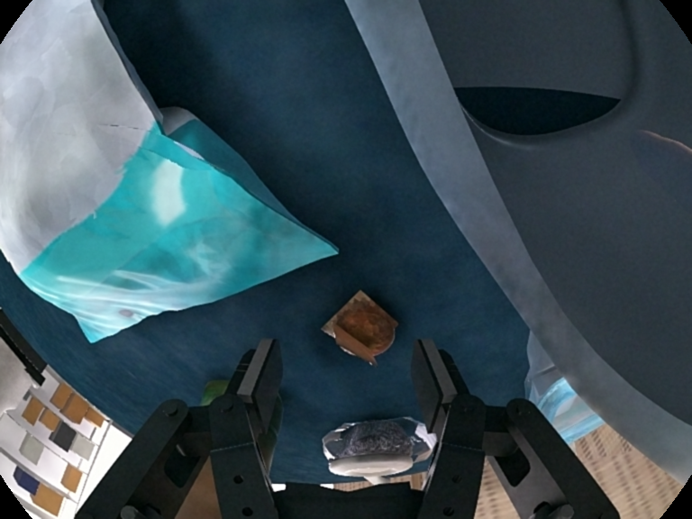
the brown wrapper near (368, 332) z distance from camera: 4.9 inches.
more remote of the spot at pixel (260, 439) and the spot at pixel (313, 158): The spot at pixel (260, 439).
sensor-to-spot at pixel (272, 168) distance: 3.9 inches.
